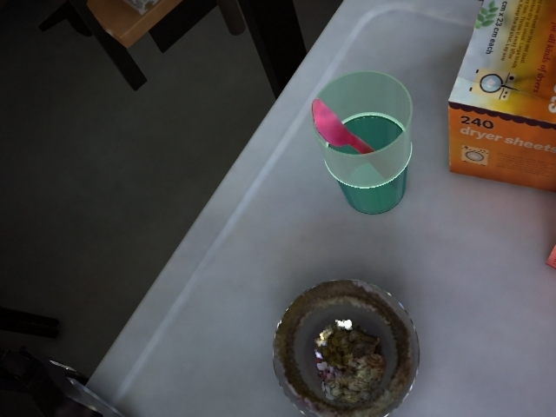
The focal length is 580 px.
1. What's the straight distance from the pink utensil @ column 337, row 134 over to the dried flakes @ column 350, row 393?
9.1 in.
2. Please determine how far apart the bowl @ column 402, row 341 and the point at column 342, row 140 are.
7.3 in.
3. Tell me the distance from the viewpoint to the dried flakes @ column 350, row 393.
20.5 in.
